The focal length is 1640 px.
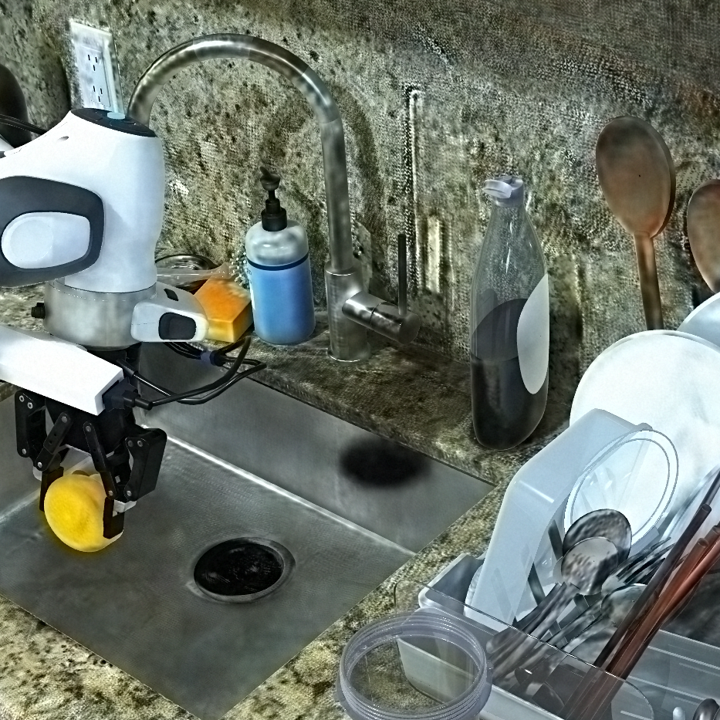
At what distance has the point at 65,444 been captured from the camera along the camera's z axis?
137.2 centimetres

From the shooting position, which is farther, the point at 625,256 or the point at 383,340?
the point at 383,340

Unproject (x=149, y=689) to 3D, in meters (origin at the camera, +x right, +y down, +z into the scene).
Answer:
(-0.169, 0.264, 1.317)

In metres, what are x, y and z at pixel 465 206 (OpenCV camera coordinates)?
(0.102, -0.148, 1.577)

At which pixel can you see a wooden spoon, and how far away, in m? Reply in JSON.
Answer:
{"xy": [624, 151], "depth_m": 1.335}

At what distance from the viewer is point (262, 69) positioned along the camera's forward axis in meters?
1.681

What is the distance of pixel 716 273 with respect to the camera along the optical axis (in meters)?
1.315

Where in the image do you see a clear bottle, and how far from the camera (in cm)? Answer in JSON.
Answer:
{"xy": [513, 303], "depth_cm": 146.3}

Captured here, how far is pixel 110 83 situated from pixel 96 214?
654mm

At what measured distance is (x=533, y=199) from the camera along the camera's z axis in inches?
59.64

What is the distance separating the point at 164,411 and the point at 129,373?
1.828 ft

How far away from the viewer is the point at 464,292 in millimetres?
1633

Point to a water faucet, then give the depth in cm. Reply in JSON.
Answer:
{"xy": [345, 344], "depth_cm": 168.6}

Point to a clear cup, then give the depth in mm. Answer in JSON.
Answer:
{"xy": [415, 708], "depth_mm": 1180}

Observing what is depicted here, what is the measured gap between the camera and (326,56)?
5.280ft

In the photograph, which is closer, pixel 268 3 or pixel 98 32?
pixel 268 3

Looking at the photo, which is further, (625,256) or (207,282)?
(207,282)

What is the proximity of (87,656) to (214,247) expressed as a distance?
25.32 inches

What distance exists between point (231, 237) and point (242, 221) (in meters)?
0.035

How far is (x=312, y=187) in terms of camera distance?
1713 millimetres

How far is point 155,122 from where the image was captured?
1.840 metres
